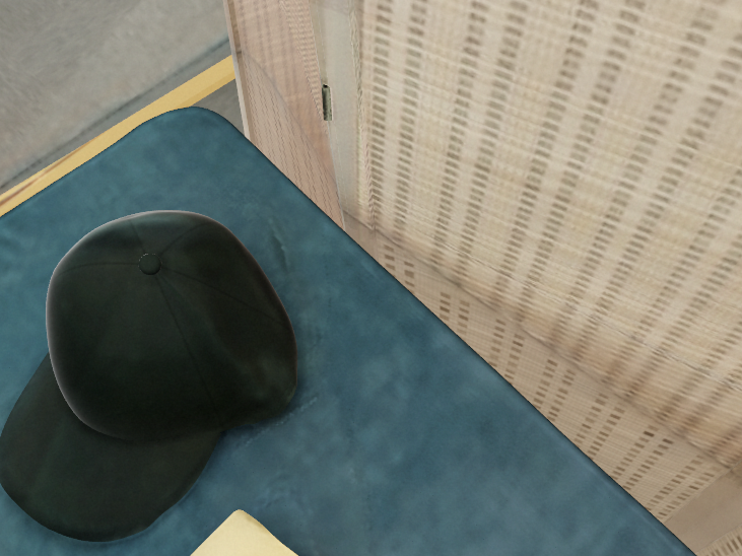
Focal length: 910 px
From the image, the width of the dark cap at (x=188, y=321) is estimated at 179mm.
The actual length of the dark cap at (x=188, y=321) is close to 255mm.
